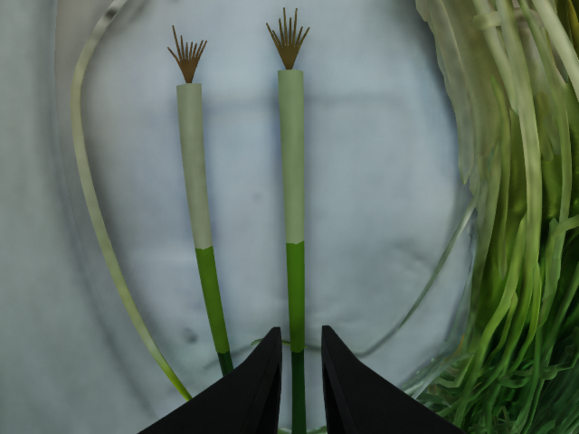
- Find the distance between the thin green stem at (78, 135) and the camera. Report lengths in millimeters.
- Roughly 90 mm.
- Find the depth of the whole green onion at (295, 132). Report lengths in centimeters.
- Roughly 8.9 cm.
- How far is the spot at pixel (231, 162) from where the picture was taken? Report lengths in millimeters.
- Roughly 99 mm.
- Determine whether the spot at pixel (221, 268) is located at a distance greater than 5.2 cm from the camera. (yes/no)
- Yes.
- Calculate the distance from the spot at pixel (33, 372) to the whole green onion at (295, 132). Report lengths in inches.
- Roughly 5.2 in.
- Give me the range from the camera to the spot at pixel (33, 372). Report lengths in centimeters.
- Roughly 7.0 cm.
